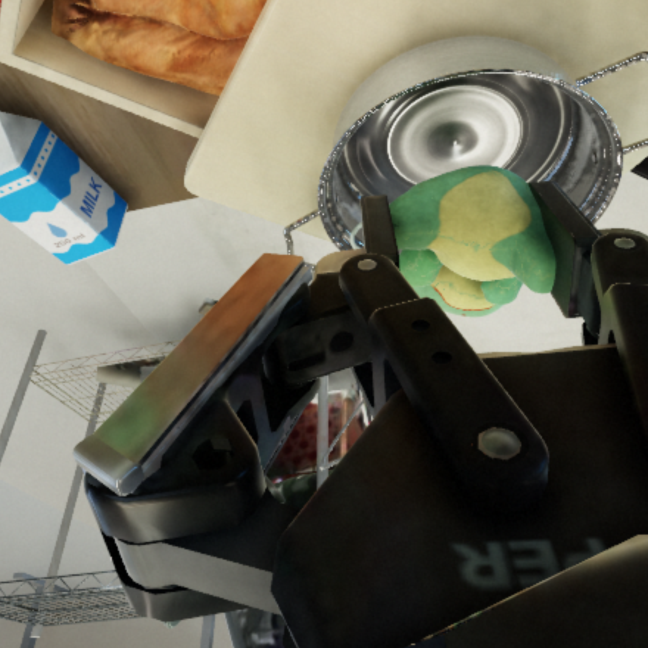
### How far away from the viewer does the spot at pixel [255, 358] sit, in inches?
approximately 4.3 in

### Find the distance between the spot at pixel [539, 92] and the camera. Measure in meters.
approximately 0.193 m

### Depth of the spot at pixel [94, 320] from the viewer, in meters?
approximately 1.826 m

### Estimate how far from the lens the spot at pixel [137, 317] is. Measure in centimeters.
approximately 181.1 cm

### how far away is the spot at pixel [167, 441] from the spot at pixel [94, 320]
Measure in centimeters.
approximately 185.8 cm

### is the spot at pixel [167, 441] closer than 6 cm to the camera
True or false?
false

